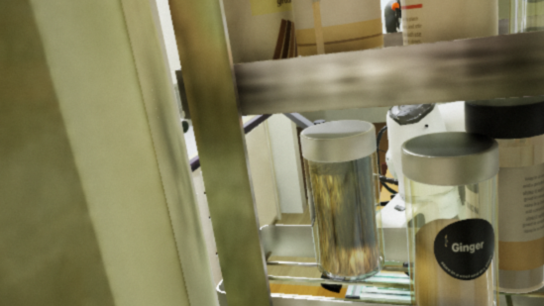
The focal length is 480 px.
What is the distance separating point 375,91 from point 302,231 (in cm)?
15.6

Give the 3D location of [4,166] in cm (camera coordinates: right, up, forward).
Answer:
(-12.0, -0.6, 21.3)

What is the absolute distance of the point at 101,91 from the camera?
9.19 inches

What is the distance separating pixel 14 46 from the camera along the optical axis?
0.22 m

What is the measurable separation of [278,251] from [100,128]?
16.3 cm

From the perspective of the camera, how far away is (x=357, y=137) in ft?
0.85

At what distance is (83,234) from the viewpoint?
0.26 metres

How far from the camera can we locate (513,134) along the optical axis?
0.754 ft

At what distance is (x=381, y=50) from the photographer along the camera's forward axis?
7.75 inches

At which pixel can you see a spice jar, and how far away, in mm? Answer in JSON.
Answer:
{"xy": [346, 187], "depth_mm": 267}

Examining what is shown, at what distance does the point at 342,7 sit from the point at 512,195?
0.417 ft

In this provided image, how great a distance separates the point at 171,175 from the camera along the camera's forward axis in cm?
24.9

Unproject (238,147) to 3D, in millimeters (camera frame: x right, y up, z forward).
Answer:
(-16, 3, 228)

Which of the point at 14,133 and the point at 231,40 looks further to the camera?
the point at 231,40

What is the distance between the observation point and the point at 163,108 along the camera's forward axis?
244 mm

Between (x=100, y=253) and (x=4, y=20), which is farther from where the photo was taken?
(x=100, y=253)

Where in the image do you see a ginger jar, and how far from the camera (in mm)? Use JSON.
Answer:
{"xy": [453, 278], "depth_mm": 225}

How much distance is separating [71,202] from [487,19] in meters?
0.22

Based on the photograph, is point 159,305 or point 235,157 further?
point 159,305
